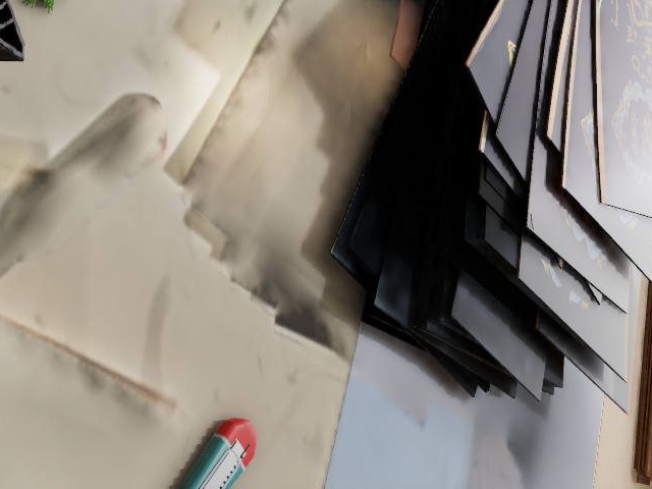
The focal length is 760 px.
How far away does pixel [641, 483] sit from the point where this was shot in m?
about 1.196 m

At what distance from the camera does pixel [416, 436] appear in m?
about 0.750 m

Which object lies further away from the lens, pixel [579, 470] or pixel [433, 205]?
pixel [579, 470]

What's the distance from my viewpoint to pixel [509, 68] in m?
about 0.669 m

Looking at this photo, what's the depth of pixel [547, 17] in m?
about 0.731 m

